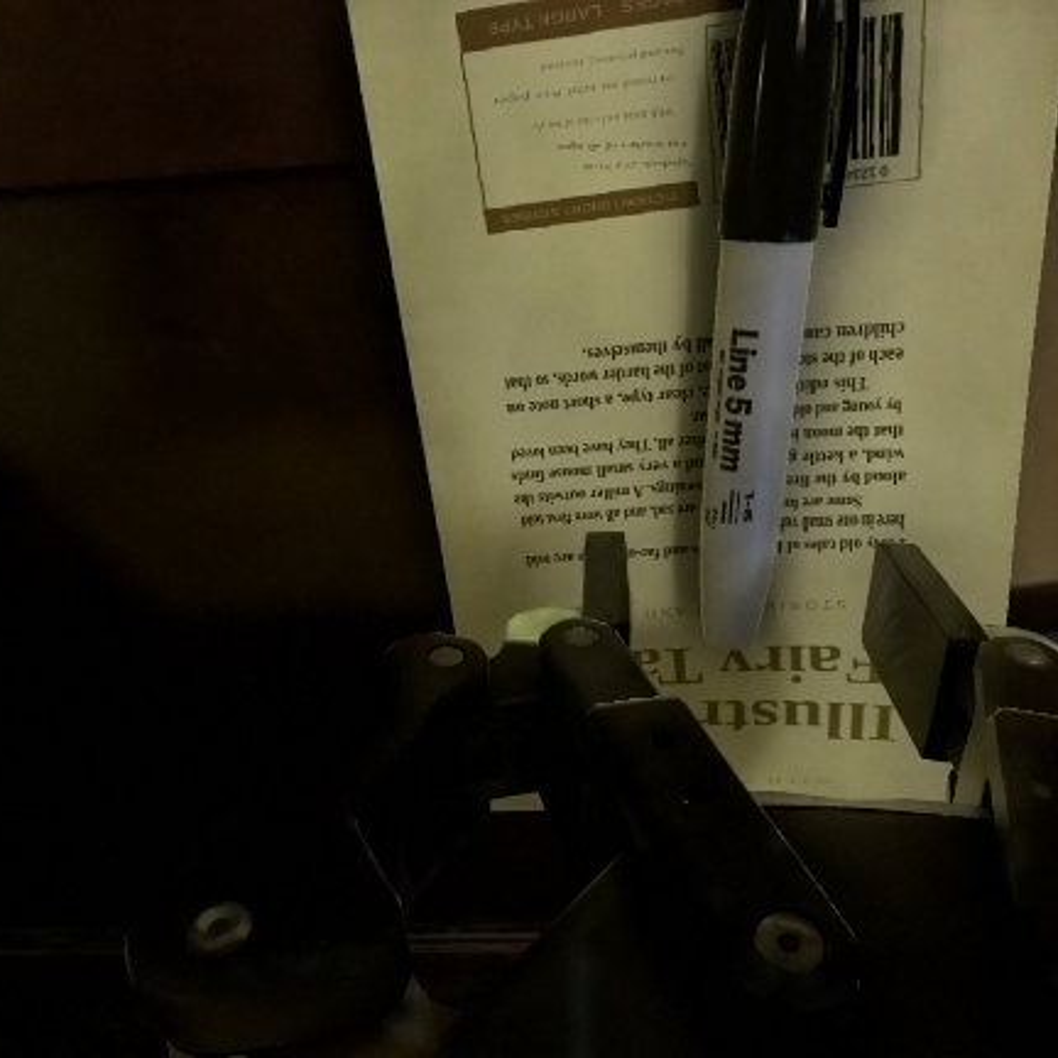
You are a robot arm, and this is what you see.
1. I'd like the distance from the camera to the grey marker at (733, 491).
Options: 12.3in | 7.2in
7.2in
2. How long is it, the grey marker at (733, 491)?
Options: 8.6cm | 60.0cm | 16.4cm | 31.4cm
8.6cm
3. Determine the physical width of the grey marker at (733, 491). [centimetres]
1.6cm
